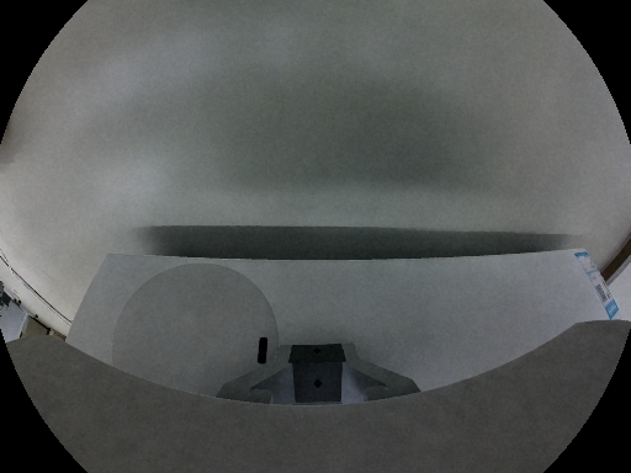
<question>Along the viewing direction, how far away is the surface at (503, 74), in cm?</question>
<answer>The z-distance from the camera to the surface at (503, 74) is 7.9 centimetres.</answer>
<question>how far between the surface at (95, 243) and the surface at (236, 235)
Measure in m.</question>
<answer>The actual distance between the surface at (95, 243) and the surface at (236, 235) is close to 0.201 metres.</answer>
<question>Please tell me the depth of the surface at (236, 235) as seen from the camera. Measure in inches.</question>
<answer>The surface at (236, 235) sits 7.0 inches from the camera.</answer>
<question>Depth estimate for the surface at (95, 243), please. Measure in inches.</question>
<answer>Measured from the camera, the surface at (95, 243) is 7.2 inches away.</answer>
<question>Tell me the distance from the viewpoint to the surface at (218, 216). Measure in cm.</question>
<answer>The surface at (218, 216) lies at roughly 16.3 centimetres from the camera.</answer>
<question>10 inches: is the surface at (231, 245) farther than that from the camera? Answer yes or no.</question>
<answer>No.</answer>
